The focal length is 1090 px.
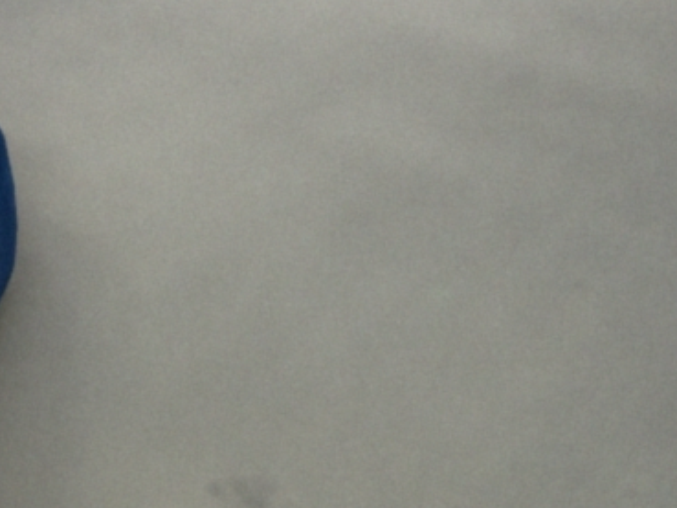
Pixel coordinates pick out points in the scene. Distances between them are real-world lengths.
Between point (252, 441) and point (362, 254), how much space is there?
2.45 inches

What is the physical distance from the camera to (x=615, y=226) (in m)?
0.259

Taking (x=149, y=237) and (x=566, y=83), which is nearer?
(x=149, y=237)

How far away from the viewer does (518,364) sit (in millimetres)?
222

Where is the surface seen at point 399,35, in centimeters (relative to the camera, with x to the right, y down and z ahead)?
(1.9, -6.8, 34.2)

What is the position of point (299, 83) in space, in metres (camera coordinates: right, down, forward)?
(-0.011, -0.050, 0.319)

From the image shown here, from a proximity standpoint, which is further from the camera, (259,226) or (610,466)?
(259,226)

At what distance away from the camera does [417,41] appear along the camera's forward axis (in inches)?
13.35

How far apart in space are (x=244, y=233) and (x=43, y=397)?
6.5 cm

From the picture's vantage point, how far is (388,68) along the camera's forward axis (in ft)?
1.066

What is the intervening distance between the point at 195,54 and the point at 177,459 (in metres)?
0.165

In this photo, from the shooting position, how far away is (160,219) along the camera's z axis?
0.872 feet

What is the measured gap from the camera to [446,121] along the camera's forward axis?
0.984 feet

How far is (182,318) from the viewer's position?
23.6 cm

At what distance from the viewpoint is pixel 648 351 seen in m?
0.224

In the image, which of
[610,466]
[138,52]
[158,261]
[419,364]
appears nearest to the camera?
[610,466]

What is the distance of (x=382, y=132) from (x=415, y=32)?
6.2 centimetres

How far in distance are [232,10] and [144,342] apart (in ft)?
0.531

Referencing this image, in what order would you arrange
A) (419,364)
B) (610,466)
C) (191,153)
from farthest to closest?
(191,153)
(419,364)
(610,466)

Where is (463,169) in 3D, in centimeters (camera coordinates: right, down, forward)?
(3.2, -2.2, 28.1)

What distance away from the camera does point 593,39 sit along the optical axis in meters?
0.338

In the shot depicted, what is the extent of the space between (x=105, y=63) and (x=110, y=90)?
0.018 metres

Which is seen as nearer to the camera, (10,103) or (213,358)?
(213,358)
